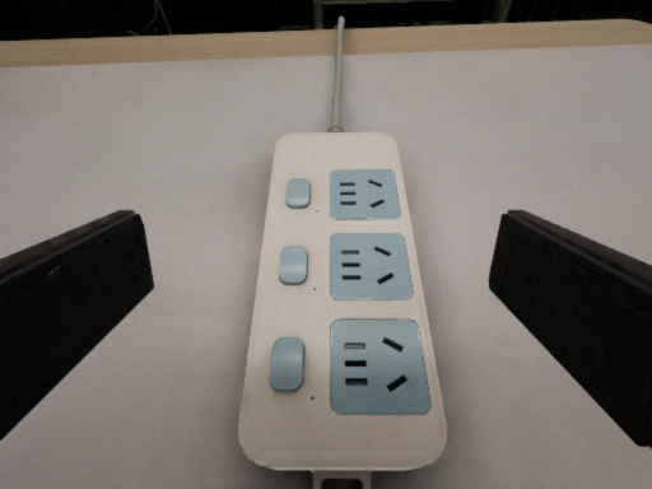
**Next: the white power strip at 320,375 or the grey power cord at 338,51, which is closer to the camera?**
The white power strip

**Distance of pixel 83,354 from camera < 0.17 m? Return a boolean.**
True

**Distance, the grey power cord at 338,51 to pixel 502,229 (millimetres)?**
261 mm

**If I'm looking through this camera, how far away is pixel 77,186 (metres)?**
0.216 m

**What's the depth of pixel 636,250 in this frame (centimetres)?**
18.3 cm

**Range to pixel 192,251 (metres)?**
0.186 m

